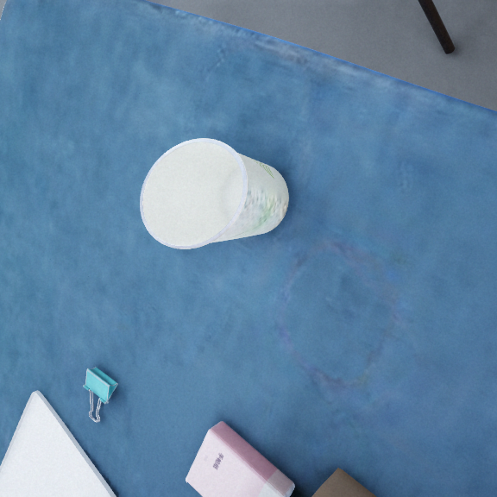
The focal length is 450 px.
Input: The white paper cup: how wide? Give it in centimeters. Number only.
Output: 6.2
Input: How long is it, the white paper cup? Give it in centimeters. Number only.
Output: 9.7
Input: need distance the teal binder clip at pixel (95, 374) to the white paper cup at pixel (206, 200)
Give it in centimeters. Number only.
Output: 20.9
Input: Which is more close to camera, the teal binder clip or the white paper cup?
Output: white paper cup
